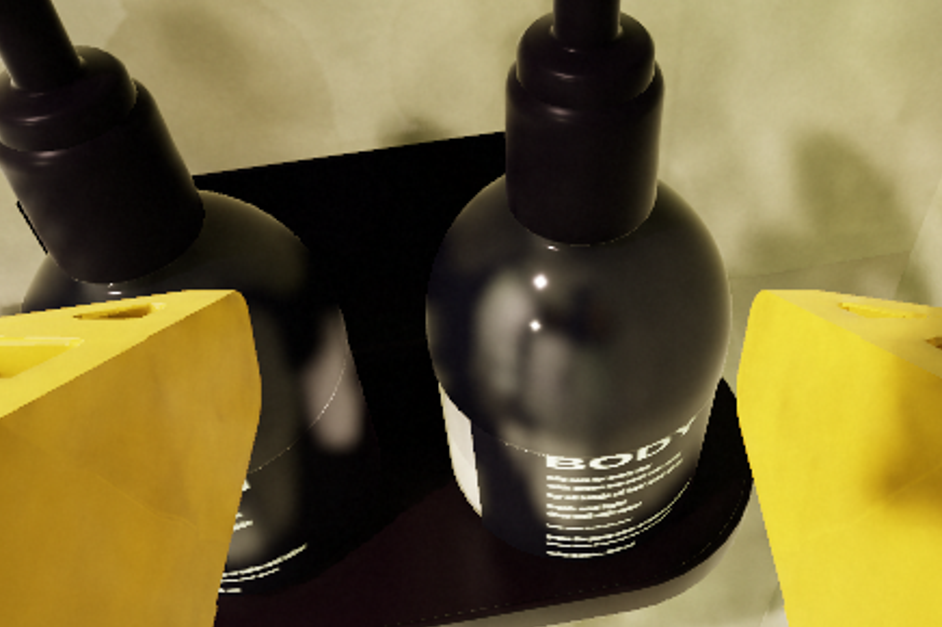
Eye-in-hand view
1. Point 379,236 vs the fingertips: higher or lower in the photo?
higher
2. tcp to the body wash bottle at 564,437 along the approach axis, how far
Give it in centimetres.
5.8 centimetres
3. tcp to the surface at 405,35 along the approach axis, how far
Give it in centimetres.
12.9 centimetres
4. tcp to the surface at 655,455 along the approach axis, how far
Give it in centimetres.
6.5 centimetres
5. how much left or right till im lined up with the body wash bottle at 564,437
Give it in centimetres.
1.4 centimetres right
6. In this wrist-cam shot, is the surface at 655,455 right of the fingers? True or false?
true
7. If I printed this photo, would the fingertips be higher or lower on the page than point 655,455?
higher
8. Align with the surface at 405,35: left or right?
left
